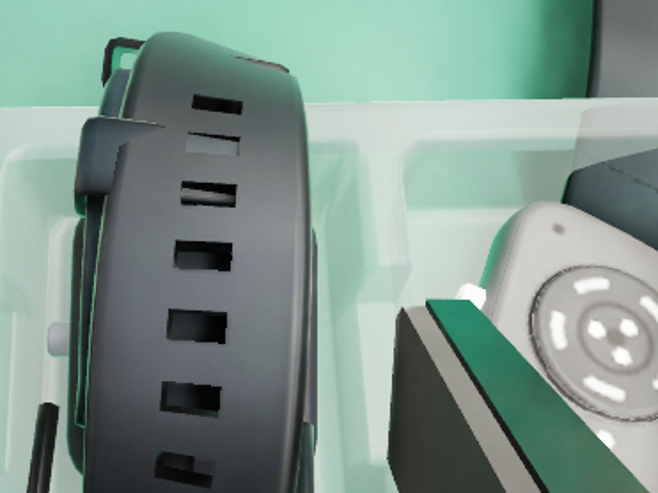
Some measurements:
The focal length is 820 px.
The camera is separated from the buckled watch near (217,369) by 72 mm.
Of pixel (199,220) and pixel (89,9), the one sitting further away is pixel (89,9).
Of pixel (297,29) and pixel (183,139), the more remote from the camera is pixel (297,29).
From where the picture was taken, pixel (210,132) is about 83 mm away.
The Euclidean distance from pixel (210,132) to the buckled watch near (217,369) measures 25 mm.
